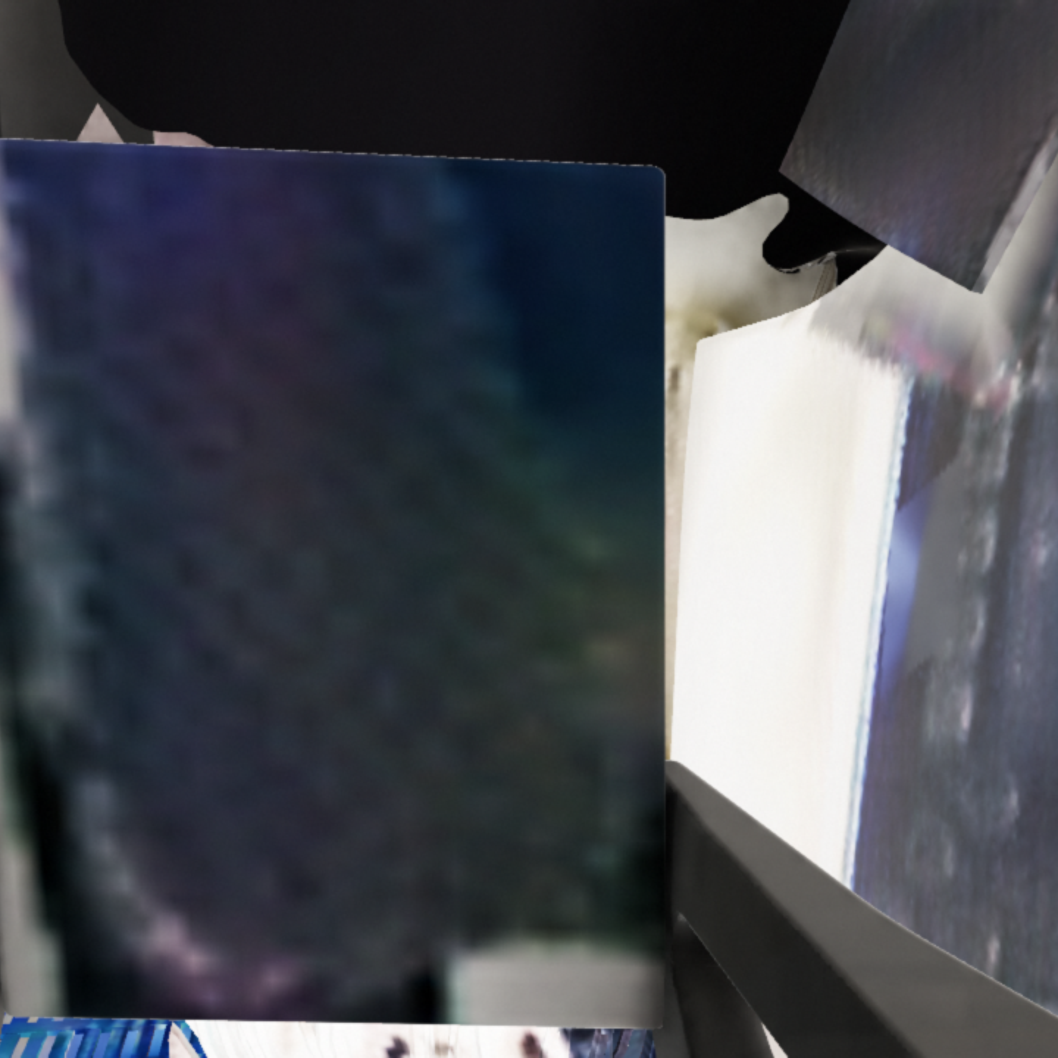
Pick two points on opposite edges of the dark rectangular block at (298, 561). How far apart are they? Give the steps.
Actual span ≈ 7.4 cm
Edge pixels: (298, 151), (298, 1022)
Span in the image = 1022 - 151 = 871 px
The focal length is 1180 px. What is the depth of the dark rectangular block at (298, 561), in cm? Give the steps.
Distance = focal length × actual span / span in the image = 1180 × 7.4 / 871 = 10.0 cm
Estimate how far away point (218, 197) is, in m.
0.093
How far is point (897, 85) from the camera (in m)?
0.194
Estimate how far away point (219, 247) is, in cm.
9.4
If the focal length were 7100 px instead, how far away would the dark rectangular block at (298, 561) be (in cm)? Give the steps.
Distance = focal length × actual span / span in the image = 7100 × 7.4 / 871 = 60.3 cm
